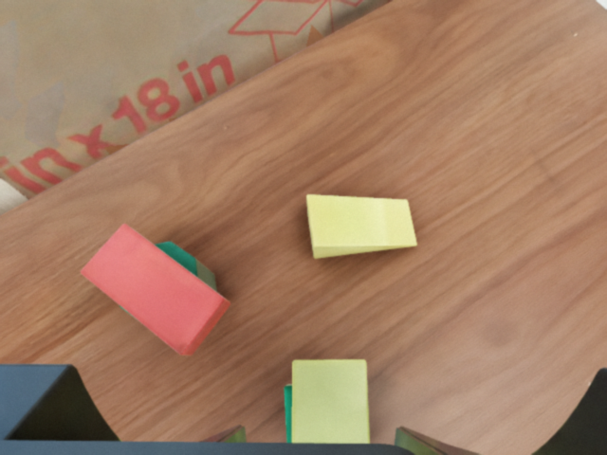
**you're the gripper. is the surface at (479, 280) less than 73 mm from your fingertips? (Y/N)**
N

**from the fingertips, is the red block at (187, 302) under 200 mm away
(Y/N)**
Y

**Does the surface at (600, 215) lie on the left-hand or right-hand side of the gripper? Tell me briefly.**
Right, judging by the image.

